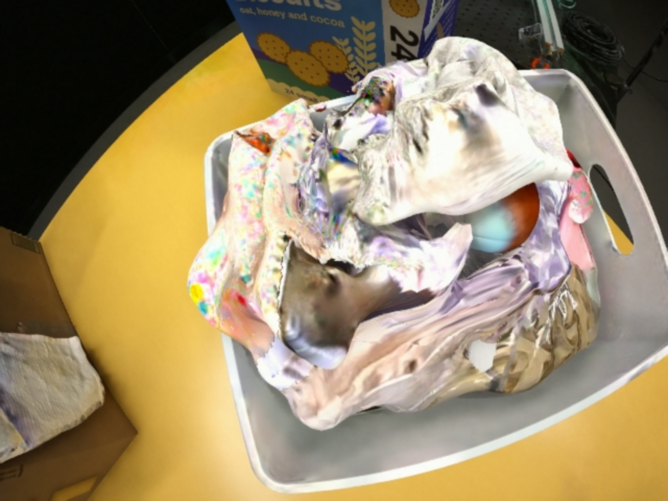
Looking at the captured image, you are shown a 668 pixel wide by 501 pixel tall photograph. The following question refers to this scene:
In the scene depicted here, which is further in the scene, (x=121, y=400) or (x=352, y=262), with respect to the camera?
(x=121, y=400)

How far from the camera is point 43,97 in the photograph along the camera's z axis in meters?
1.086

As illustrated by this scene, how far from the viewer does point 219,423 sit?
34.9 cm

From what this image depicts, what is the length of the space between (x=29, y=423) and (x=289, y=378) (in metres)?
0.300

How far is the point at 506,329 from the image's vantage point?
0.749 feet

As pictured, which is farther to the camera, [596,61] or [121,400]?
[596,61]

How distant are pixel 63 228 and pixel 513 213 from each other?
28.31 inches

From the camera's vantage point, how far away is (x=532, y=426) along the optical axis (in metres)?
0.165

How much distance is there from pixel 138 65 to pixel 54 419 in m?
1.992

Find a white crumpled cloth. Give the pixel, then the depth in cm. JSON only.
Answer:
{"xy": [461, 138], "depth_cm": 13.4}

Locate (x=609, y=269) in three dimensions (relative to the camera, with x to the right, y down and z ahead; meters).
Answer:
(0.300, 0.021, 0.256)

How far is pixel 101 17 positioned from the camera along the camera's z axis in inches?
40.90

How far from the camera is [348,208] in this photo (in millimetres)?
190

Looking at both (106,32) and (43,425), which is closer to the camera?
(43,425)

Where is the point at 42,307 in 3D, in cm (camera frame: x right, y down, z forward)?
(-48.4, 9.4, 36.6)

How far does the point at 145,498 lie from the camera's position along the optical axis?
32.6 cm

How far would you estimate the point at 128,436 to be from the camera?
333 mm

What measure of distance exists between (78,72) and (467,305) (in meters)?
2.070
